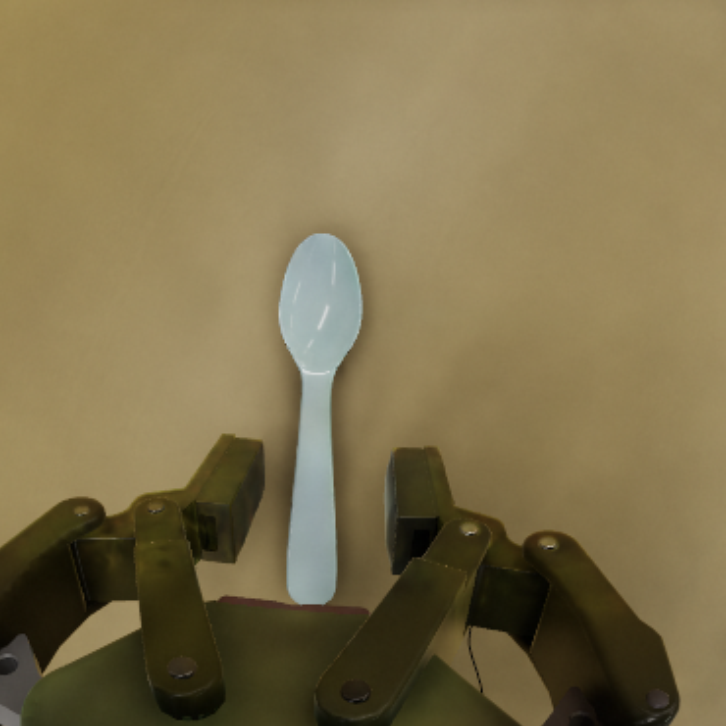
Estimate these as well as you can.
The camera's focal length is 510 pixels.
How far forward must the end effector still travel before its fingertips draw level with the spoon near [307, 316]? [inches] 1.7 in.
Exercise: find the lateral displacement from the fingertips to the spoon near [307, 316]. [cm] Left by 1.2 cm.
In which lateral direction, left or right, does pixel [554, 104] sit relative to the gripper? Right.
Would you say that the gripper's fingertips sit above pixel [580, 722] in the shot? Yep.
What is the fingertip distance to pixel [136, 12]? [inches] 9.8 in.
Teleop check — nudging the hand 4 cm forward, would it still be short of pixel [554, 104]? Yep.
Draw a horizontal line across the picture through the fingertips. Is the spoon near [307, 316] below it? Nope.
